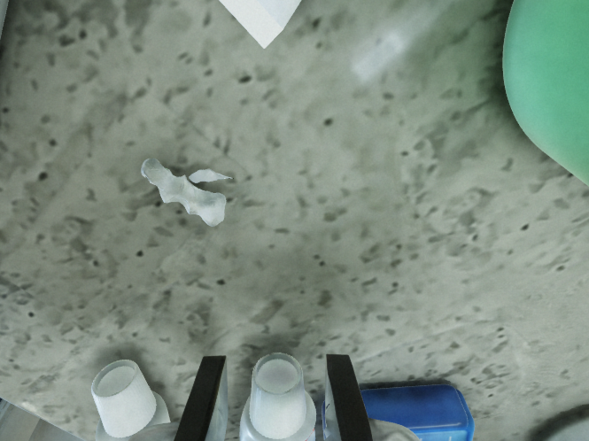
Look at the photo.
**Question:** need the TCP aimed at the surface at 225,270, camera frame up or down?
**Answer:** Up

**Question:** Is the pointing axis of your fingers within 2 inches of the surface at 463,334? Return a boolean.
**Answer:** False

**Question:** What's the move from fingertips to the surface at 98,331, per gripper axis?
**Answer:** Left: 2.4 inches / up: 0.4 inches / forward: 0.5 inches

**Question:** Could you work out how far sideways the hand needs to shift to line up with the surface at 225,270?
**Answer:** Left: 0.6 inches

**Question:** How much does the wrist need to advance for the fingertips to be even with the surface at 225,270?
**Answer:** 0.2 inches

